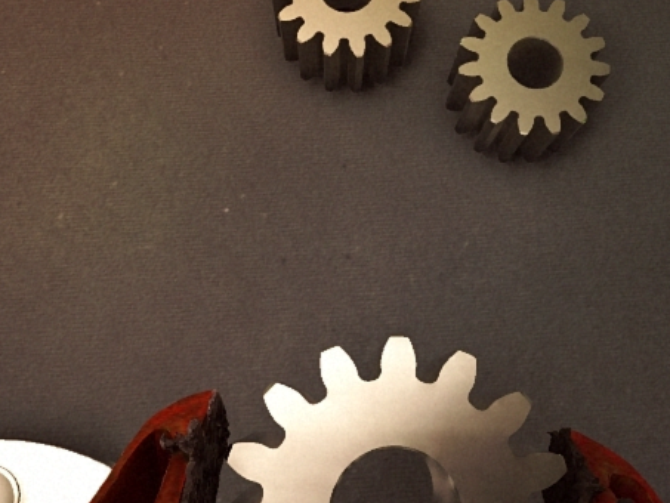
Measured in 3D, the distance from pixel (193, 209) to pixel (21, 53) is seventy-four millimetres.
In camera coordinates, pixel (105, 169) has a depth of two hundred nineteen millimetres.
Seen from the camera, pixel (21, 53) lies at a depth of two hundred twenty-six millimetres.
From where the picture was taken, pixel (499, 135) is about two hundred fourteen millimetres away.
